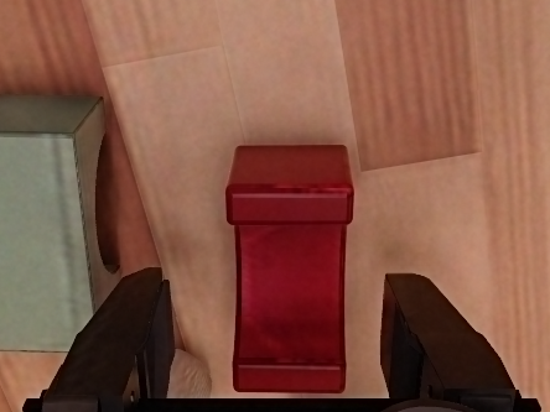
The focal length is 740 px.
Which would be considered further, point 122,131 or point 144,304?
point 122,131

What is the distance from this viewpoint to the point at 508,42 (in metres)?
0.179

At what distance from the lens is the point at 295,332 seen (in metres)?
0.195

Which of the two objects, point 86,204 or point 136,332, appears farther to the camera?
point 86,204

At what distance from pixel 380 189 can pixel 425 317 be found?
52 millimetres

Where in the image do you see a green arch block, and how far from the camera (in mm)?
(22,264), 177 mm

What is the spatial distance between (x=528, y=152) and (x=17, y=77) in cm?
13.2

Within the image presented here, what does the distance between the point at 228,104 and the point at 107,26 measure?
3.5cm

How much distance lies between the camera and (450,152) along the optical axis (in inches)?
7.57

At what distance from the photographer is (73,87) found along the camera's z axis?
0.188 metres

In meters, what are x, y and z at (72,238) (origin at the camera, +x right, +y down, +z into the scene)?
(-0.048, 0.008, 0.174)

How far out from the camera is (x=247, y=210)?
6.64 inches

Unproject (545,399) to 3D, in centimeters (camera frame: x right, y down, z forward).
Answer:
(8.3, 5.9, 22.6)

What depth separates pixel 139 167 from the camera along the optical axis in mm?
197

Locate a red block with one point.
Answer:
(274,253)

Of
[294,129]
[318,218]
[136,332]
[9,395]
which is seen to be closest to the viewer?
[136,332]

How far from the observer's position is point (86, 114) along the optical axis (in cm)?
17.5

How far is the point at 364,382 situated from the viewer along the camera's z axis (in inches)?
8.88

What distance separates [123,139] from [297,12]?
56 mm
